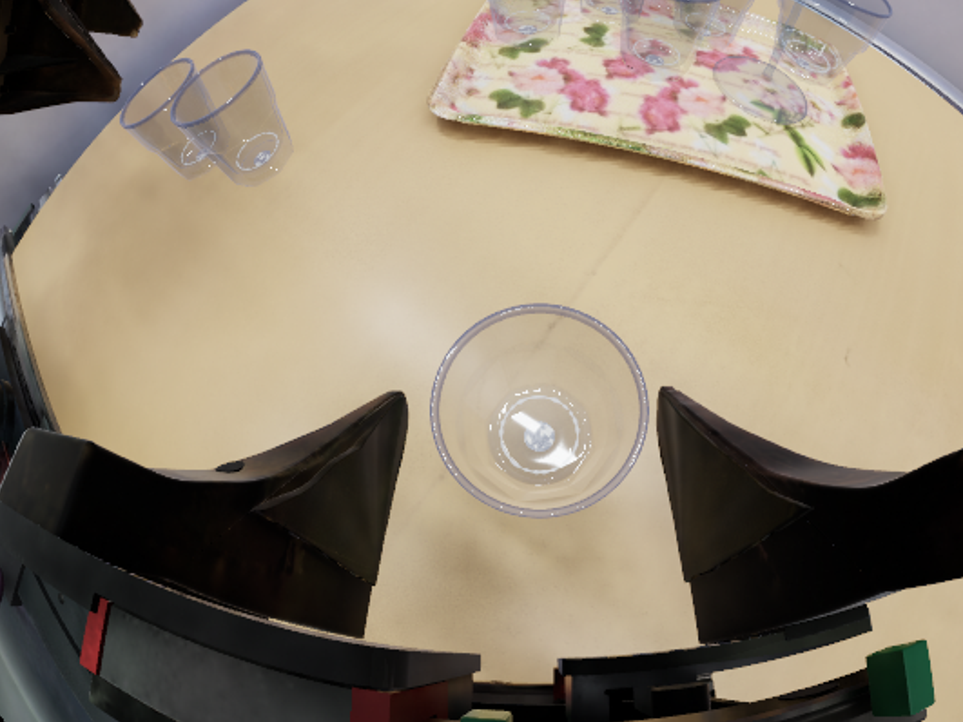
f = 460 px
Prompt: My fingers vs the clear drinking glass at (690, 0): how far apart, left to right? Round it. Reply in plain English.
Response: Close to 9 cm right.

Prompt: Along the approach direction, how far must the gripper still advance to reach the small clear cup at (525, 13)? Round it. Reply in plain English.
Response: Roughly 24 cm ahead of the tips.

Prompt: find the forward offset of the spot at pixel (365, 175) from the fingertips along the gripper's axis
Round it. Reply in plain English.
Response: Approximately 15 cm.

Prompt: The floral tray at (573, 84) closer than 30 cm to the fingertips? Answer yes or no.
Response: Yes

